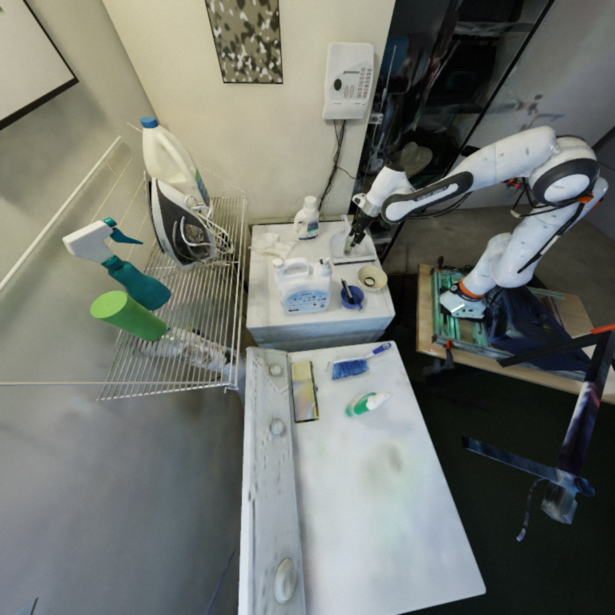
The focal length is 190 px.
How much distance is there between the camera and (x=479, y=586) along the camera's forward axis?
539 mm

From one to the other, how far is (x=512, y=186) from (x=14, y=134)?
1.82 m

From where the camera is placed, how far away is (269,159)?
97.4 cm

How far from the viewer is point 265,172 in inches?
40.21

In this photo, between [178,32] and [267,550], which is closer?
[267,550]

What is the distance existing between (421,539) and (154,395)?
93.9 cm

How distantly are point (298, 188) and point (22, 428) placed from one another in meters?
1.26

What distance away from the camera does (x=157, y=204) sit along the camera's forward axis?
0.46 metres

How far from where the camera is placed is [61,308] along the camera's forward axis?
385 millimetres

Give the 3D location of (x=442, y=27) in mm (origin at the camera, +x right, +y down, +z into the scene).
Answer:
(843, -1748, 1192)

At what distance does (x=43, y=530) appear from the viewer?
324mm

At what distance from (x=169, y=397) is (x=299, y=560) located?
615 mm

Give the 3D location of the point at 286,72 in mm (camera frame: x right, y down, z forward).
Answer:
(-82, -910, 739)

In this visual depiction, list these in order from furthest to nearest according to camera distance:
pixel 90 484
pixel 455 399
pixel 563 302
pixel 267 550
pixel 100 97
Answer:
pixel 455 399
pixel 563 302
pixel 100 97
pixel 267 550
pixel 90 484

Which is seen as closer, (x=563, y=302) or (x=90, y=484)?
(x=90, y=484)

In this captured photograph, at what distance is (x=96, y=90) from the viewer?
0.52 meters

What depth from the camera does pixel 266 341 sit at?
3.249ft
